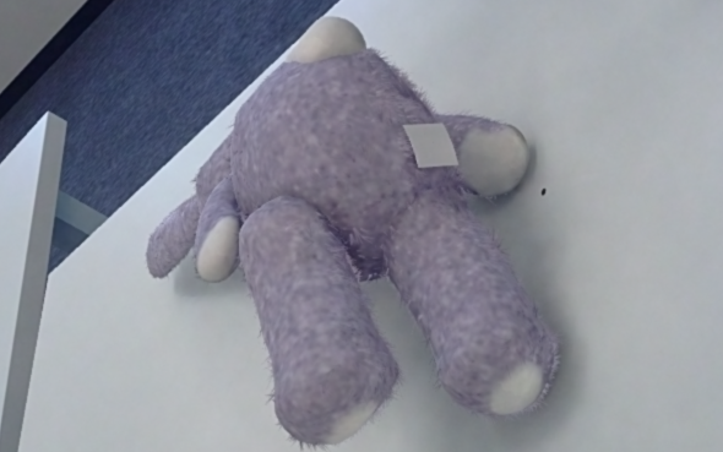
Distance of the purple rabbit doll at (282,185) from the lens? -> About 0.628 metres.
whats closer to the camera point (135,410) or point (623,385) -> Point (623,385).
Which of these two is further from the camera: point (656,70), point (684,332)? -> Point (656,70).
Please identify which of point (596,88) and point (342,342) is nearest the camera. -> Point (342,342).
Estimate the distance from the camera to point (272,93). -> About 0.640 metres.
